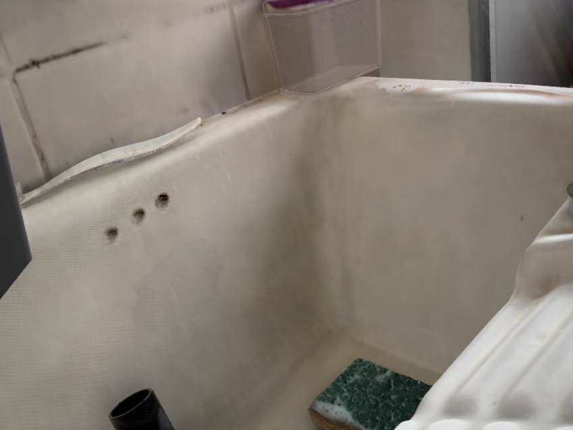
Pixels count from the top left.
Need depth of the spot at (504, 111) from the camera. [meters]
0.476 m
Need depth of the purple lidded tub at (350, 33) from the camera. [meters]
0.586 m
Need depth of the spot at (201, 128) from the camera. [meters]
0.542 m
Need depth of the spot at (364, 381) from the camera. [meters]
0.588 m
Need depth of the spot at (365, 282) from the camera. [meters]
0.643 m
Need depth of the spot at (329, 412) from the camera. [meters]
0.562 m
